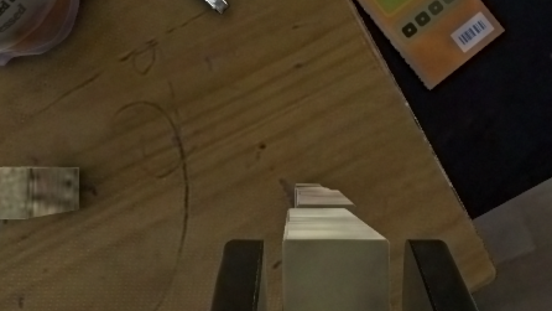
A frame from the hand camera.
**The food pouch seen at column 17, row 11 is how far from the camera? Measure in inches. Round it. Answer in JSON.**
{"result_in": 13}

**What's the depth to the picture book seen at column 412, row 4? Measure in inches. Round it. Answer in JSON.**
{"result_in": 36}

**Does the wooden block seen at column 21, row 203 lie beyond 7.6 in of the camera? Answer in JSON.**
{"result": true}

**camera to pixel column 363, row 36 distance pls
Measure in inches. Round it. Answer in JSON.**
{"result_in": 15}

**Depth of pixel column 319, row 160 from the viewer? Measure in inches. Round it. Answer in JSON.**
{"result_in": 15}

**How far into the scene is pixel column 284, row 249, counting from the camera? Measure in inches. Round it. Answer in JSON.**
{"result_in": 4}

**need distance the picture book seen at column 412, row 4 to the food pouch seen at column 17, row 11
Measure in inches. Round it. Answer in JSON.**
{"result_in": 27}

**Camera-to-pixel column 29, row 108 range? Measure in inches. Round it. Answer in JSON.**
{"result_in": 16}

